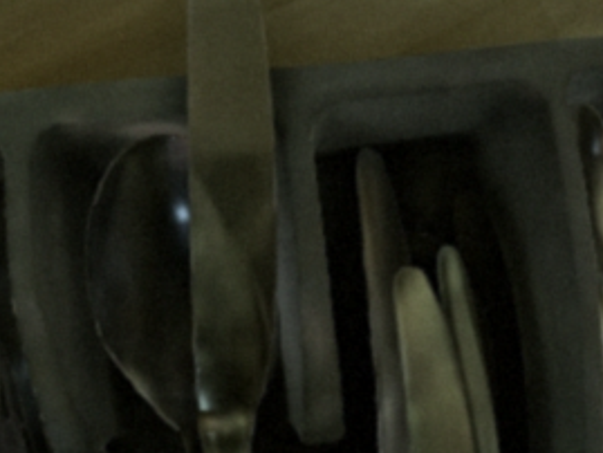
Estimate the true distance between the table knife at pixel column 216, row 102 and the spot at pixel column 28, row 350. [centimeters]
7.0cm
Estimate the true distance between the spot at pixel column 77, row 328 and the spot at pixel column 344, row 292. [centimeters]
7.3cm
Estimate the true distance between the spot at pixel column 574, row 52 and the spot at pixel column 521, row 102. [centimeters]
1.9cm
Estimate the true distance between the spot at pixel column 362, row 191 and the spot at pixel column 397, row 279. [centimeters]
2.4cm
